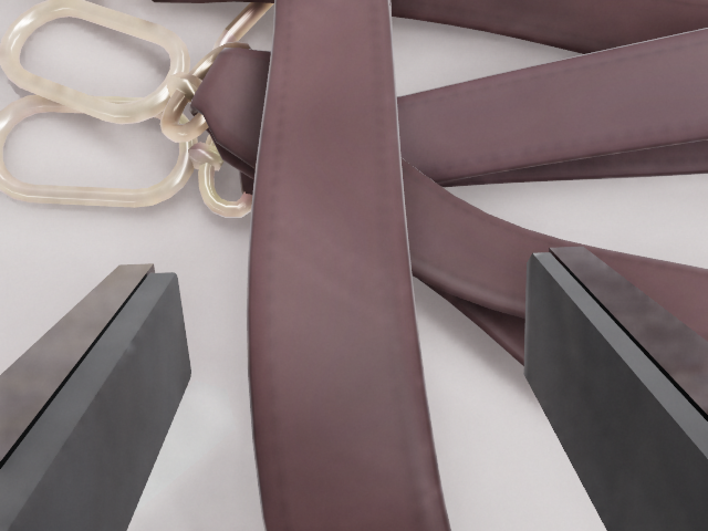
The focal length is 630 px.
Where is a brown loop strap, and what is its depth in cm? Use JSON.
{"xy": [329, 60], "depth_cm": 9.7}
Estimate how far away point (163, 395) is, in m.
0.07
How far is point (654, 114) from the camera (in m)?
0.11
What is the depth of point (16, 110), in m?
0.13
